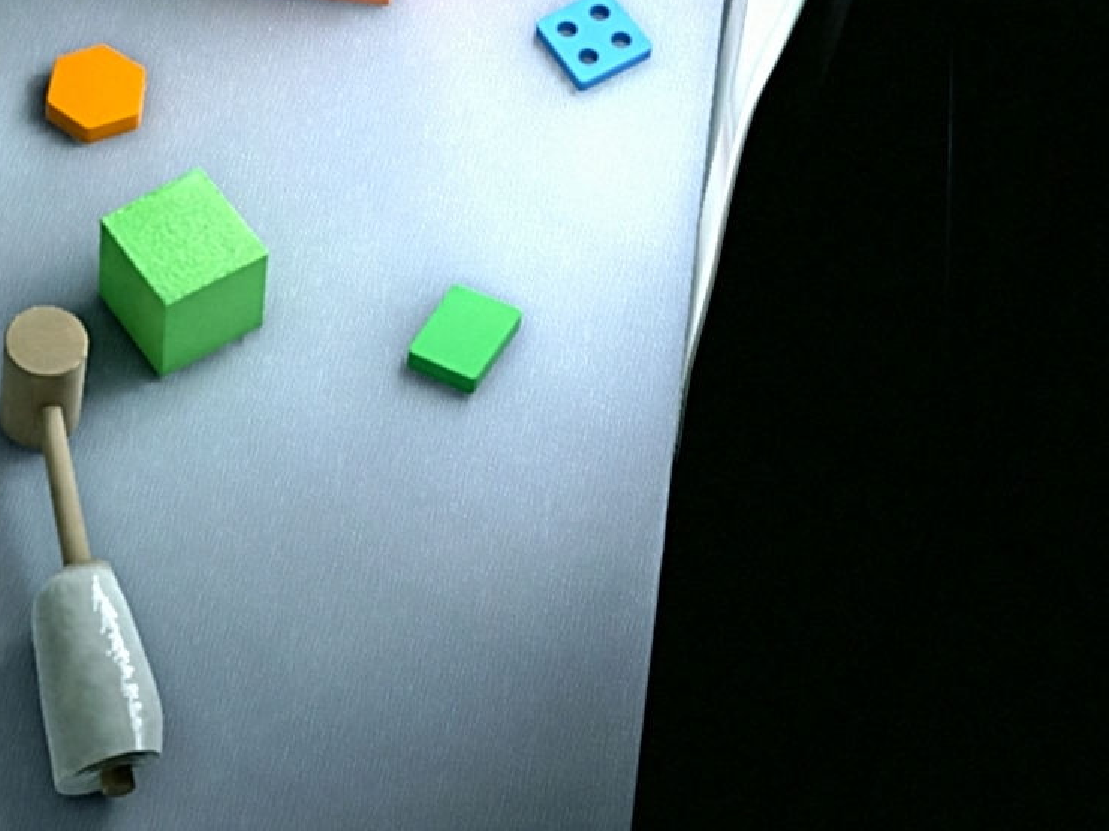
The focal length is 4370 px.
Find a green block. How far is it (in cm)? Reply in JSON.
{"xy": [478, 327], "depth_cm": 209.1}
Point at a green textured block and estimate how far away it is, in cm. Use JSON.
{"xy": [190, 292], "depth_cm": 203.5}
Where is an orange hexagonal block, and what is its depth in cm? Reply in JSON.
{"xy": [81, 93], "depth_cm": 215.8}
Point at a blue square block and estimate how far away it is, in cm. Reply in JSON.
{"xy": [575, 48], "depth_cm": 219.8}
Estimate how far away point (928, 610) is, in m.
2.161
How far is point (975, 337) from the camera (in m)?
2.000
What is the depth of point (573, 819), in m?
1.957
